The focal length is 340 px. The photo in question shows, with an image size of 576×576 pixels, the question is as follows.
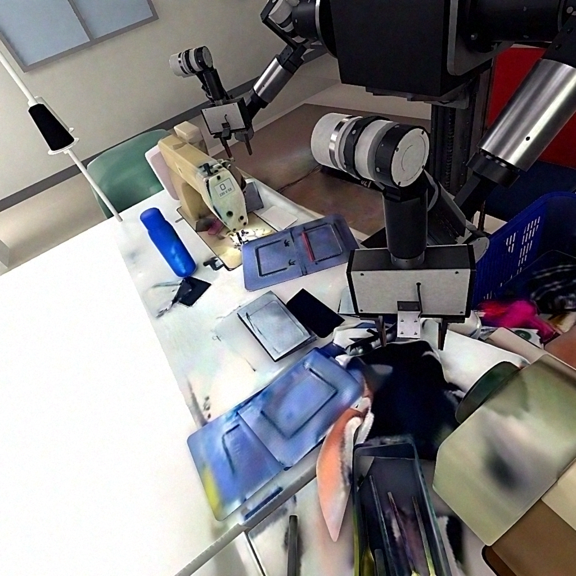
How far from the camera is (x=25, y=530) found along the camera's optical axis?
567 millimetres

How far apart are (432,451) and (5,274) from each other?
4.779 ft

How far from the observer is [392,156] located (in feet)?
0.984

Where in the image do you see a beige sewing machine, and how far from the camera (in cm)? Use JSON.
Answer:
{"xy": [224, 194], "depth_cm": 82.4}

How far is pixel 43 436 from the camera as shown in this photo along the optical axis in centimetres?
69.1

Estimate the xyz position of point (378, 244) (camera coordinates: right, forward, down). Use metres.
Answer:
(0.384, 1.445, -0.184)

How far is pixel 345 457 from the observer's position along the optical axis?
1.563 ft

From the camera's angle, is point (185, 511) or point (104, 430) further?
point (104, 430)

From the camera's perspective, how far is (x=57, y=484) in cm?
61.0

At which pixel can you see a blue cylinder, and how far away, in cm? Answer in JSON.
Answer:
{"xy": [166, 233], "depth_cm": 83.6}

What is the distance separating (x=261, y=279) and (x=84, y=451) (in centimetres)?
49.8

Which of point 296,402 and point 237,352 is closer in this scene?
point 296,402

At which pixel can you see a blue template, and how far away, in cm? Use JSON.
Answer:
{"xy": [226, 454], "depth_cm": 56.1}

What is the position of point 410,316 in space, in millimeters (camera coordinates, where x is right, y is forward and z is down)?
(156, 435, 37)

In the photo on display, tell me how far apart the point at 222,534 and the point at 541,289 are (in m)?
0.998

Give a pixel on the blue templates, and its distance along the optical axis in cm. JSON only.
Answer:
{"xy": [323, 380], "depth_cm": 59.7}

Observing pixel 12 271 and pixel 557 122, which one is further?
pixel 12 271

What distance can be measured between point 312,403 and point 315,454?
78mm

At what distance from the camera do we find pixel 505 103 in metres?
1.346

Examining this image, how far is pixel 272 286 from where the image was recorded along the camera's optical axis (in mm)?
819

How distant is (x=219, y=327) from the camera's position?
2.532 feet
